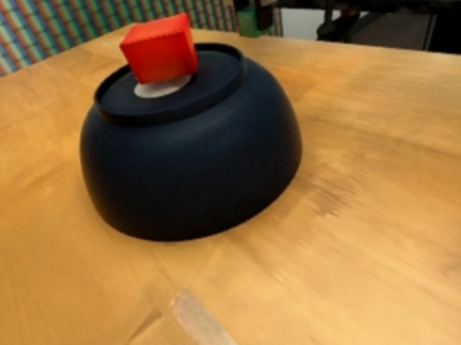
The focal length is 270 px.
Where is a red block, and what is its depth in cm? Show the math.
Pixel: (143, 53)
Endpoints: (125, 59), (193, 42)
Apparent size = √((193 - 125)² + (59 - 42)²) = 70 px
Actual size ≈ 4.2 cm
Depth = focal length · actual size / apparent size = 270 · 4.2 / 70 = 16.2 cm
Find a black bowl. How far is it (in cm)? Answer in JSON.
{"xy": [134, 165], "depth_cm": 14.6}
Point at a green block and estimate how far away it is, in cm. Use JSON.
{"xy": [251, 29], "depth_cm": 31.4}
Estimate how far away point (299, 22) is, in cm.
167.9
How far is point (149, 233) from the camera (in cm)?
15.8
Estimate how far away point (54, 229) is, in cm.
18.7
